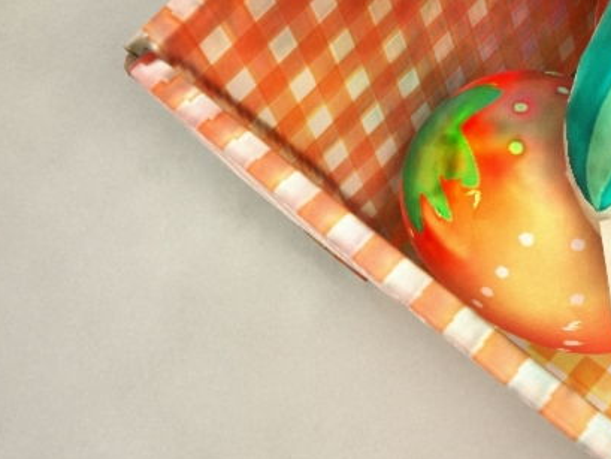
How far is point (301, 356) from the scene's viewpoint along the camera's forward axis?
24.5 cm

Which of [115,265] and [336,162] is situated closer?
[336,162]

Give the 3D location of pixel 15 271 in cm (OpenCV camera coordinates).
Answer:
(-7.3, 1.1, 26.6)

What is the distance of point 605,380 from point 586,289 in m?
0.04

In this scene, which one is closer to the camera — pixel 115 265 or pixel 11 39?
pixel 115 265

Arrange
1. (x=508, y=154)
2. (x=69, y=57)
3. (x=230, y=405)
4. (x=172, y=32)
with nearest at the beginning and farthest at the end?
1. (x=172, y=32)
2. (x=508, y=154)
3. (x=230, y=405)
4. (x=69, y=57)

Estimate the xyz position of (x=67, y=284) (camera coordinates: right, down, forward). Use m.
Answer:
(-0.059, 0.014, 0.262)

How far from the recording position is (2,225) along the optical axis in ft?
0.89

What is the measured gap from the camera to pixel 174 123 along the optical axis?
276mm

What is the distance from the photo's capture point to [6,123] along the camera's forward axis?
284 mm

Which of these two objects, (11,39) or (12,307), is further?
(11,39)

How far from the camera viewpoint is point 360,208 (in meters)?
0.23

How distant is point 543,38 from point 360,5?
6.5cm

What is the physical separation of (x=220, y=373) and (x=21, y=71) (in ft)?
0.35

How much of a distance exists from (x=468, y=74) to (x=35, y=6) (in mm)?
136

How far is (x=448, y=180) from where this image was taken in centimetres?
19.9

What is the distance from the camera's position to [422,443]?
233 mm

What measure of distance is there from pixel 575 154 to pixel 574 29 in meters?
0.09

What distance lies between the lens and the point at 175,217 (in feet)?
0.87

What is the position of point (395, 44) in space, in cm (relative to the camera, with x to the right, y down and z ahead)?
(1.8, -3.6, 20.6)

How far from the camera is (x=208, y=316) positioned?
0.25 metres

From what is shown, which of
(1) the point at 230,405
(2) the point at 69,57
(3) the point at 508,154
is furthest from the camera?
(2) the point at 69,57

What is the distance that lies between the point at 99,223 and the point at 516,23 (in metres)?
0.11
